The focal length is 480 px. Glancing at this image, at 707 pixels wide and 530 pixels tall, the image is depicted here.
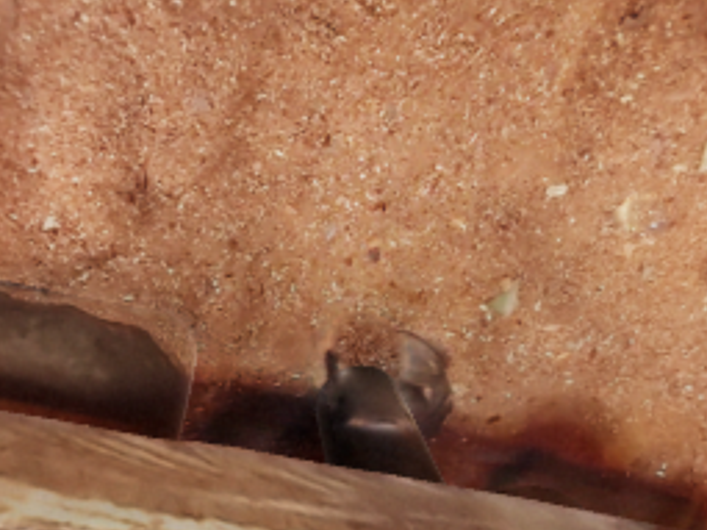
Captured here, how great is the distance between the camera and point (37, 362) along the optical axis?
30.1 cm

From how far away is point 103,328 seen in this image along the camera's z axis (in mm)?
365

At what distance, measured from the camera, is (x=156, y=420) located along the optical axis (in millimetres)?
287

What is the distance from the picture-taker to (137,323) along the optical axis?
1.268ft

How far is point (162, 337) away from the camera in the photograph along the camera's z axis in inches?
14.81

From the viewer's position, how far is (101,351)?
33.4cm

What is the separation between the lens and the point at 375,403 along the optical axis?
482mm

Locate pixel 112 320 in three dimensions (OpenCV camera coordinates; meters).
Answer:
(-0.206, 0.046, 0.381)

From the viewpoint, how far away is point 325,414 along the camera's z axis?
50.3 centimetres

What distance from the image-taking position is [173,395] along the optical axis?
321 millimetres
